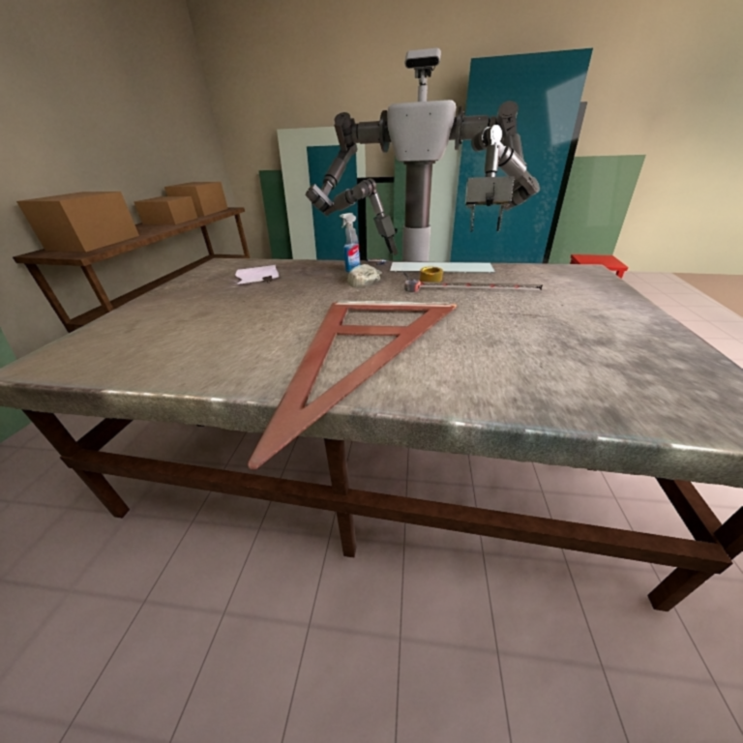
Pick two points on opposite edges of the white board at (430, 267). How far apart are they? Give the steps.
Actual size ≈ 50.7 cm
Opposite edges: (390, 267), (492, 267)
Size in pixels = 492 - 390 = 102 px
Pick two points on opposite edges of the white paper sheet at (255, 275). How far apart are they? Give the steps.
Actual size ≈ 18.7 cm
Opposite edges: (239, 278), (278, 273)
Size in pixels = √((278 - 239)² + (278 - 273)²) = 39 px
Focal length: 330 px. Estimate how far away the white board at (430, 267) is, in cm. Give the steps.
Distance from the camera = focal length · actual size / size in pixels = 330 · 50.7 / 102 = 164.0 cm
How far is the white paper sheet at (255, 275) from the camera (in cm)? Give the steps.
Distance from the camera = focal length · actual size / size in pixels = 330 · 18.7 / 39 = 158.2 cm
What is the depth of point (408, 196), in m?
1.770
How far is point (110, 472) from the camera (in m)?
1.169
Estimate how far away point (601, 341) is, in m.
1.025
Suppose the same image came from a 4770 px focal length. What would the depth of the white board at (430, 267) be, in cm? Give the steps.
Distance from the camera = focal length · actual size / size in pixels = 4770 · 50.7 / 102 = 2371.0 cm
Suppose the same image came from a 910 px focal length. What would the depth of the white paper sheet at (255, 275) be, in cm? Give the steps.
Distance from the camera = focal length · actual size / size in pixels = 910 · 18.7 / 39 = 436.3 cm
